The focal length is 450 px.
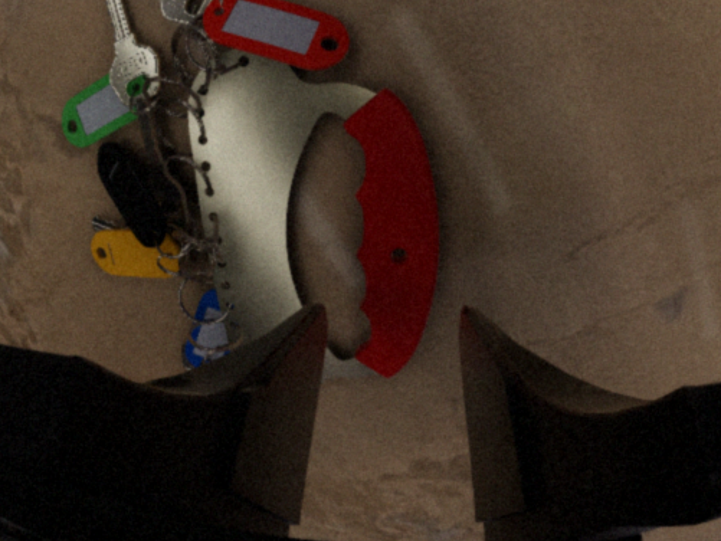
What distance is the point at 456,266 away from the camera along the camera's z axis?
0.172 metres

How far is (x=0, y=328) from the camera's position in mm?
229

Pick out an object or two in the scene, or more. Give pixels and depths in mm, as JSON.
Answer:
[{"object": "grey keyring", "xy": [248, 141], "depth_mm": 150}]

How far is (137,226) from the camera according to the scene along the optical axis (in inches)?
6.48

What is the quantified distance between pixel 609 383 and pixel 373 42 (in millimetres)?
184

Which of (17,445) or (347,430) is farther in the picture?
(347,430)

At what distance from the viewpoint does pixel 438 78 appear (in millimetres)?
139

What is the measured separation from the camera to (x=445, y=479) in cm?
23.7

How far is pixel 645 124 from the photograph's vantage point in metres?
0.135

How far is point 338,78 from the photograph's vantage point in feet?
0.469

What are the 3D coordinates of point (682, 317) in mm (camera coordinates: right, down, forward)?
(148, 23, 171)

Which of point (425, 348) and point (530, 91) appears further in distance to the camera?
point (425, 348)

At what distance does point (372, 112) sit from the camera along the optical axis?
0.140 meters

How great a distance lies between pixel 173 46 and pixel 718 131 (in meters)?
0.207

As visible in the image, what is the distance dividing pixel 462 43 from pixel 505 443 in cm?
12.0

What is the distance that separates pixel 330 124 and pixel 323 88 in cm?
1.4

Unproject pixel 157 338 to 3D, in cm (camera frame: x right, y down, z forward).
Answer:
(-10.1, 3.4, 20.9)

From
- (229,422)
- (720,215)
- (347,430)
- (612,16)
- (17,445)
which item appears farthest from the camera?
(347,430)
